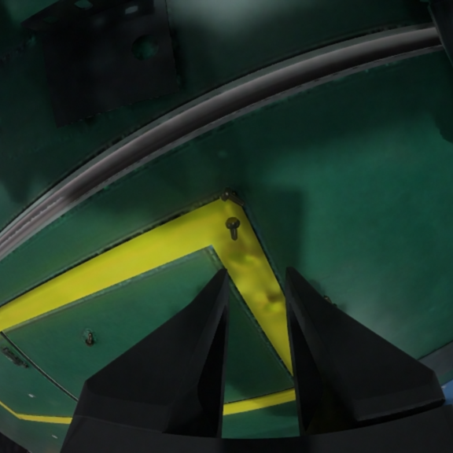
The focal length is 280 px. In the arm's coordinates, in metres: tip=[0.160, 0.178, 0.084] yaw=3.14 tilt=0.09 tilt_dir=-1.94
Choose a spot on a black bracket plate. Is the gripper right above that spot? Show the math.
Black bracket plate: at (439, 357)
Going straight down, the gripper lands at: (254, 246)
Gap right in the picture ~ 0.168 m
Gap up in the picture ~ -0.130 m
Picture right, in the arm's axes = (cos(yaw), sin(yaw)) = (cos(3.14), sin(3.14)) = (-1.000, 0.002)
Picture up, in the arm's axes = (-sin(yaw), cos(yaw)) = (-0.002, -1.000)
Move = gap right * picture right + gap up * picture up = 0.168 * (-1.000, 0.002) + (-0.130) * (-0.002, -1.000) = (-0.168, 0.130) m
New position = tip + move = (0.160, 0.178) + (-0.168, 0.130) = (-0.008, 0.308) m
Distance to move = sqrt((-0.168)**2 + 0.130**2) = 0.212 m
Lined up (within 0.02 m)? 0.212 >= 0.02, so no
